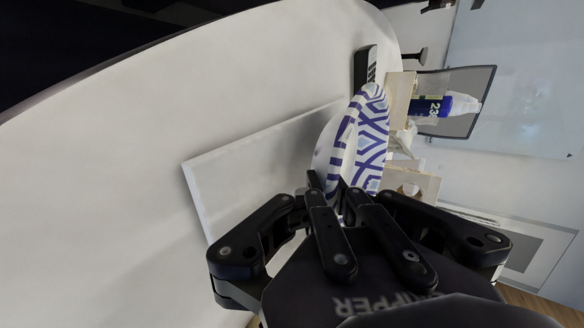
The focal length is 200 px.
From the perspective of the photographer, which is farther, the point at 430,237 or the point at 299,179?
the point at 299,179

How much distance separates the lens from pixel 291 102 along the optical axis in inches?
6.75

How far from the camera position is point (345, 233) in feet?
0.303

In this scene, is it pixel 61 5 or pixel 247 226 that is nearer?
pixel 247 226

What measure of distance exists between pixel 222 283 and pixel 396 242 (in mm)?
70

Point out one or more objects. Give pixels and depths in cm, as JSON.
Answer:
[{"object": "blue spray bottle", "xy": [430, 109], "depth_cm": 46.6}]

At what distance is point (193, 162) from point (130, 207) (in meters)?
0.031

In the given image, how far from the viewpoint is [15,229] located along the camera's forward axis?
6.1cm

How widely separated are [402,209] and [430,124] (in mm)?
658

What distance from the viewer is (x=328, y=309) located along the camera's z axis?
6.0cm

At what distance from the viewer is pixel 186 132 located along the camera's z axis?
10.0 cm

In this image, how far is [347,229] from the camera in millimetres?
95

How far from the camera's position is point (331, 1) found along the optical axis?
19.5cm

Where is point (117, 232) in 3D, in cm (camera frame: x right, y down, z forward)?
(-7.4, 2.9, 8.3)

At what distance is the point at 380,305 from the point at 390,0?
427 mm

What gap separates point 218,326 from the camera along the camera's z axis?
0.484 feet

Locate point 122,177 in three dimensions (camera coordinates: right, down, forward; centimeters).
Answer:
(-7.0, 0.6, 8.1)

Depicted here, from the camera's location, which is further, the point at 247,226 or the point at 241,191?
the point at 241,191
